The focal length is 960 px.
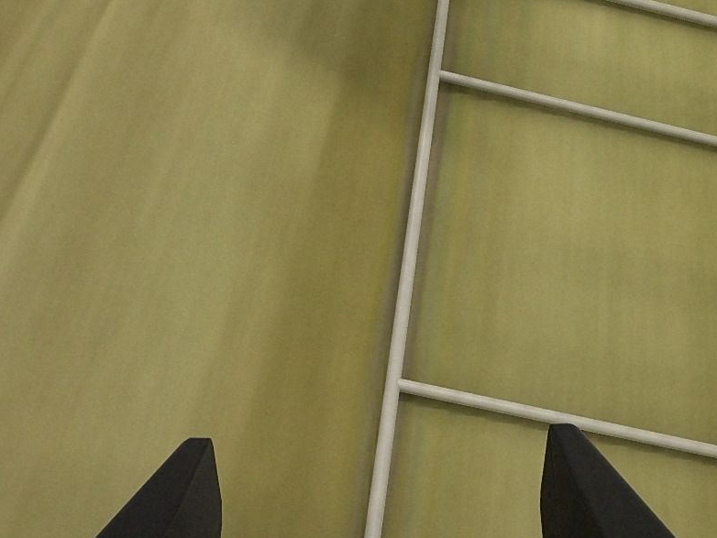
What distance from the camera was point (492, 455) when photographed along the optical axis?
10.20 inches

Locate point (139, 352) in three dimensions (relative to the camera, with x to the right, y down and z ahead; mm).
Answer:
(-58, 22, 258)

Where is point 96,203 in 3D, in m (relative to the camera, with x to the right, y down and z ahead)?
(-0.076, -0.019, 0.282)

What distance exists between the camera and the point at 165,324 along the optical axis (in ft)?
0.87

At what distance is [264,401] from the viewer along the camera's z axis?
25.6cm

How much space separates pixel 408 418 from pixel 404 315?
30 mm

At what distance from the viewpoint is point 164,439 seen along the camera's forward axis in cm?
24.6

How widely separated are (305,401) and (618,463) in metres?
0.09

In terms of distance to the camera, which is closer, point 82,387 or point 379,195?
point 82,387

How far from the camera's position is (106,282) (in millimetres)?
268

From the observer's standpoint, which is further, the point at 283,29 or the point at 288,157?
the point at 283,29

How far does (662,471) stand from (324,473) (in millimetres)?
96

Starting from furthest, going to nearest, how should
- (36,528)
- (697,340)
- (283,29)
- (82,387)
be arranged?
1. (283,29)
2. (697,340)
3. (82,387)
4. (36,528)

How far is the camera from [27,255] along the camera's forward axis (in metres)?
0.27

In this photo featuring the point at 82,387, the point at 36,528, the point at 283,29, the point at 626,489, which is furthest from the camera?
the point at 283,29

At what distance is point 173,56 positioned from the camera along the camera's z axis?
0.32 metres

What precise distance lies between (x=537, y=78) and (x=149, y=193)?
0.15 m

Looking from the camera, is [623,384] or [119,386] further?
[623,384]

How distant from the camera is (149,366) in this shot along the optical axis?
256mm

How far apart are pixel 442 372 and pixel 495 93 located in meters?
0.12

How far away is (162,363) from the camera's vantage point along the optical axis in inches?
10.14

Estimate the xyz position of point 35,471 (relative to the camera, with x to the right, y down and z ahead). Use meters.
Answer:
(-0.078, 0.049, 0.236)

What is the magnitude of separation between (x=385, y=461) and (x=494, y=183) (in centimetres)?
10.9
